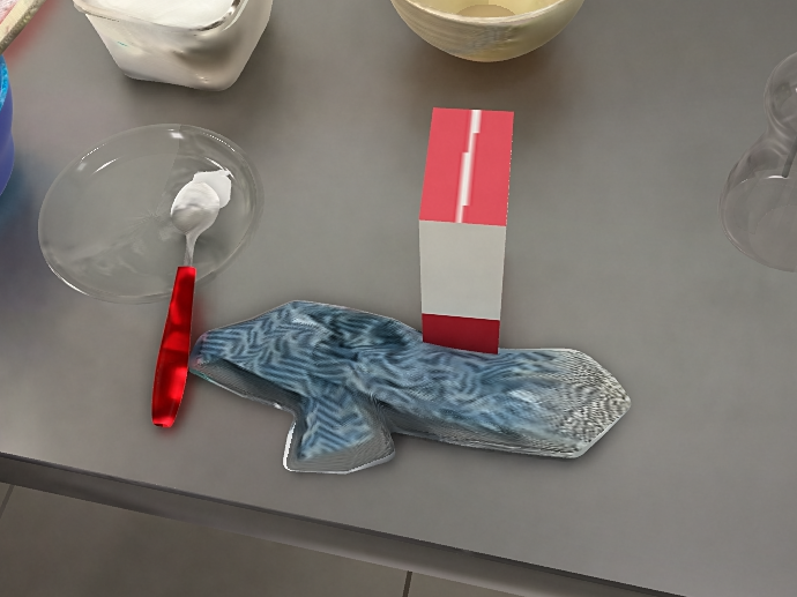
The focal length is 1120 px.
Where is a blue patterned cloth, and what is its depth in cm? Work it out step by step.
Location: (560, 404)
Edge pixels: (189, 370), (608, 430)
Size in pixels = sqrt((608 - 189)^2 + (430 - 370)^2) = 423 px
Physical size: about 23.0 cm
Depth = focal length * physical size / size in pixels = 1120 * 23.0 / 423 = 60.9 cm
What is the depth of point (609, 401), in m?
0.596
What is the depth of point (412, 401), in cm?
59.8
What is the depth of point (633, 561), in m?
0.546
